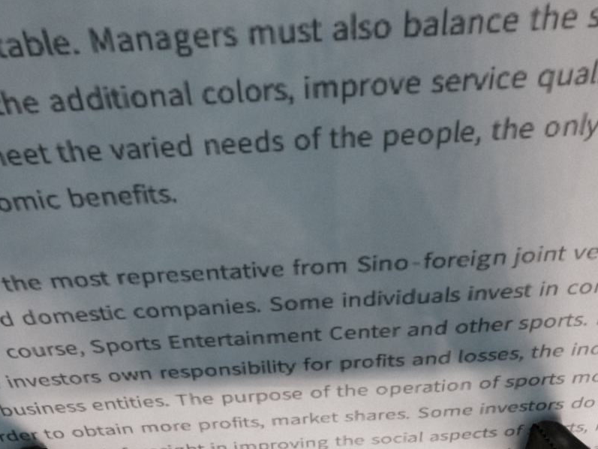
(1) depth from camera for the point at <7, 357>
(Unit: centimetres)
Solution: Roughly 8.3 centimeters.
(2) Depth estimate for the point at <276, 291>, please. (Unit: centimetres)
Solution: Roughly 7.8 centimeters.
(3) How do the point at <290, 52> and the point at <490, 347> compare, which is closer to the camera?
Solution: The point at <290, 52>.
(4) From the camera, how far is the point at <283, 134> (centimetres)?
Solution: Roughly 6.6 centimeters.
(5) I want to know how far the point at <214, 345> is from the point at <290, 52>. (Unit: centimetres)
Solution: Roughly 4.6 centimeters.
